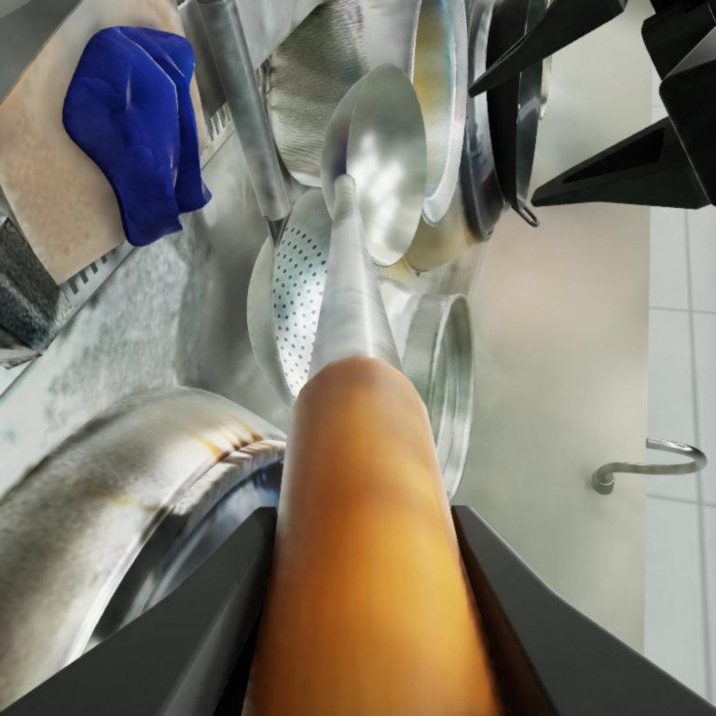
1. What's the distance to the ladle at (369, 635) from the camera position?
6.6 cm
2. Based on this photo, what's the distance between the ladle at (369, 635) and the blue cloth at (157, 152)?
39.0 cm
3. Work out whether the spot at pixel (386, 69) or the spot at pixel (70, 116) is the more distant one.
the spot at pixel (386, 69)
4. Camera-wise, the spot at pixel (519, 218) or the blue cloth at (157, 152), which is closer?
the blue cloth at (157, 152)
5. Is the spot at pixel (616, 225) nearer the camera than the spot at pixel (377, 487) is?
no
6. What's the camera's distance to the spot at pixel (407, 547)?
8.1 cm
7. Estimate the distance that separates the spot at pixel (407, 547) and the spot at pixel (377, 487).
1.3 cm
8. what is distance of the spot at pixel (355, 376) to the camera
12.4 cm
